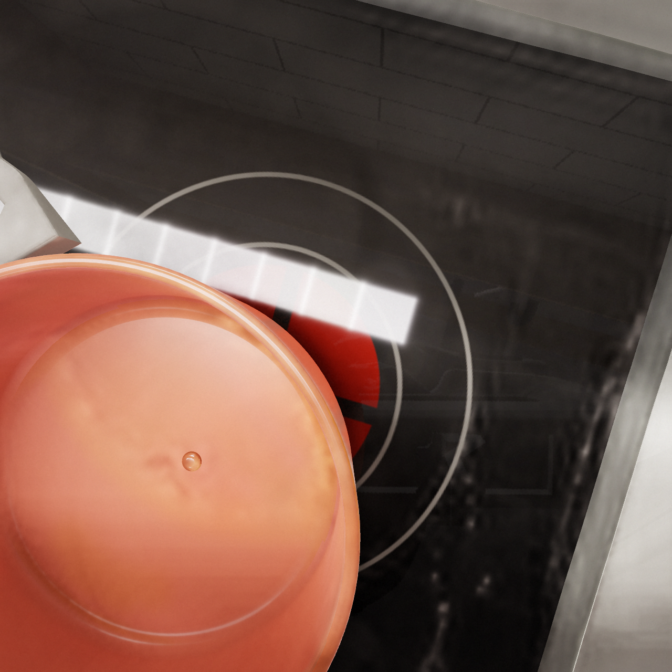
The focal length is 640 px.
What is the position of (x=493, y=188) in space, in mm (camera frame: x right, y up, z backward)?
(33, 31, -134)

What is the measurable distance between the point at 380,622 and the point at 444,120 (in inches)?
4.22

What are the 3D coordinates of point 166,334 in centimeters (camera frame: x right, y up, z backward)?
(-3.6, 0.0, -13.5)

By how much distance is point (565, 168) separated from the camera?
133 mm

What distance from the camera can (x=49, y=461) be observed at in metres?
0.14

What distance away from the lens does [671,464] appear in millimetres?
137

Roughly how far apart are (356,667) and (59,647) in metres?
0.06

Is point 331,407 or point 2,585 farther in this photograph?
point 2,585

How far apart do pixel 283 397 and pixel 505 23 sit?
0.296ft

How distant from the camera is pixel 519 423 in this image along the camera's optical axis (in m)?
0.13

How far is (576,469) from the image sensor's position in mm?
134

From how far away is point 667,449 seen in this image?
13.7 centimetres

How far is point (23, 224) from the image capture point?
0.10 m

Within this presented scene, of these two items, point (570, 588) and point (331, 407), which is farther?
point (570, 588)

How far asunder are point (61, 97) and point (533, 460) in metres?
0.13

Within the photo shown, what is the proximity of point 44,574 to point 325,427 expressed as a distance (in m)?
0.08

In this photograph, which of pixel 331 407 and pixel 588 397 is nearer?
pixel 331 407

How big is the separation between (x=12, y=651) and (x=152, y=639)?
2.7cm

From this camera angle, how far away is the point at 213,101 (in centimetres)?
13.6

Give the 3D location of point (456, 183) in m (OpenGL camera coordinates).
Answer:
(0.025, 0.032, -0.134)

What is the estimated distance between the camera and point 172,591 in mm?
136
